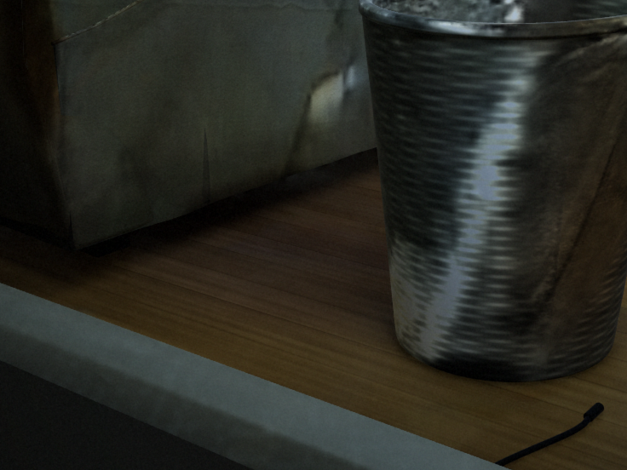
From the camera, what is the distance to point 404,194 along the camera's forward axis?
100.7 centimetres

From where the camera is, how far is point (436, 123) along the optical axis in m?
0.947

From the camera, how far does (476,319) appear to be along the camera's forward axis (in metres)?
1.008

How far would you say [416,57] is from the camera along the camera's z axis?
36.83 inches

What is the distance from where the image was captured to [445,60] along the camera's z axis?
919 millimetres

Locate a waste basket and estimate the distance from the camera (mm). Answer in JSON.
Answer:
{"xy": [569, 129], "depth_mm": 928}

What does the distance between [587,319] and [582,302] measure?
0.071 feet

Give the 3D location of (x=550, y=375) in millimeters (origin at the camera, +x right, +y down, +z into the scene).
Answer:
(215, 128, 1030)

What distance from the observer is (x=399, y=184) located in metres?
1.010

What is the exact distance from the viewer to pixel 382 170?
103.9cm

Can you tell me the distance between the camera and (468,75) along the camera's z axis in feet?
3.003

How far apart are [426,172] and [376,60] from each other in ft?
0.347

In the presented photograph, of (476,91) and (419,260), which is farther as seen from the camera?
(419,260)

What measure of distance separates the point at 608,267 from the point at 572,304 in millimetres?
47

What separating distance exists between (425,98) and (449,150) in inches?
1.87

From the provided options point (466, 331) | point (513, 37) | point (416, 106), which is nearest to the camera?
point (513, 37)

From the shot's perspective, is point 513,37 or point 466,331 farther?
point 466,331

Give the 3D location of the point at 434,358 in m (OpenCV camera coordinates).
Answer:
(0.112, 0.115, 1.052)
